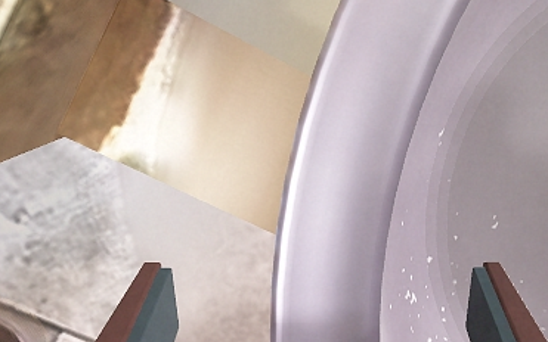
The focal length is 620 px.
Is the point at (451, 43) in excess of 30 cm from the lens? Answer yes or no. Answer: No
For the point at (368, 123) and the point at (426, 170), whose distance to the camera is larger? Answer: The point at (426, 170)
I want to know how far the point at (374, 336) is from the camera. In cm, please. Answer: 15.2 cm
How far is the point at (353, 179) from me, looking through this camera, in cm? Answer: 14.4 cm
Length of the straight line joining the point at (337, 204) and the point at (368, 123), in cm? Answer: 2.0 cm
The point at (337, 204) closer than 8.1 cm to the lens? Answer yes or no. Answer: No
